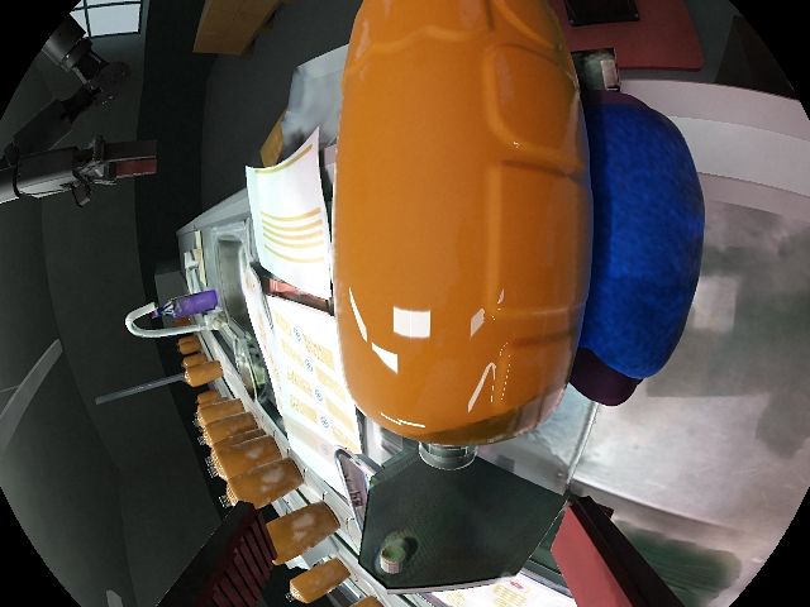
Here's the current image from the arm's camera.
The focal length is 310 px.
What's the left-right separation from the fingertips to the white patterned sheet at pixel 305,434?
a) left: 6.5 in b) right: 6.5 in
a) left: 6.5 in

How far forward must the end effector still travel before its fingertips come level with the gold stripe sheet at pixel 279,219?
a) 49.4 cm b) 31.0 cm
b) 31.0 cm

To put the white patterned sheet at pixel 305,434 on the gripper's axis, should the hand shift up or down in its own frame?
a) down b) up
a) down

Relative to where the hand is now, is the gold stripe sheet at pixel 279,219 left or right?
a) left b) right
a) left

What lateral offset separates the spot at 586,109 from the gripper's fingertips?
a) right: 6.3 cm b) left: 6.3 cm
a) right: 6.3 cm

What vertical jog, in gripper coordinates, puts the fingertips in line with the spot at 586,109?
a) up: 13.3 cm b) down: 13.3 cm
a) up: 13.3 cm

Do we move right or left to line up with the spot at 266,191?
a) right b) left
b) left

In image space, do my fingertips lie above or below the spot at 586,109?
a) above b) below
b) below

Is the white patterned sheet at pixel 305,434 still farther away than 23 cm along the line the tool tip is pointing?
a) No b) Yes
b) Yes

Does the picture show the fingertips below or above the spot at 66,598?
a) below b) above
b) above

